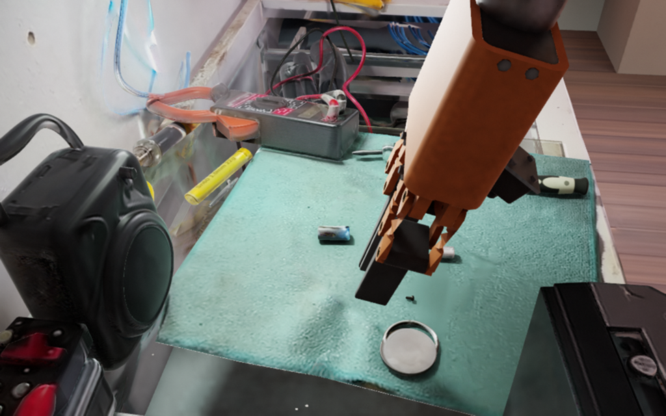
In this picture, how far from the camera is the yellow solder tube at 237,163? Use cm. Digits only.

58.6

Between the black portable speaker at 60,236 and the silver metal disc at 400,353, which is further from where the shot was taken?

silver metal disc

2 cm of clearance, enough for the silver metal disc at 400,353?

no

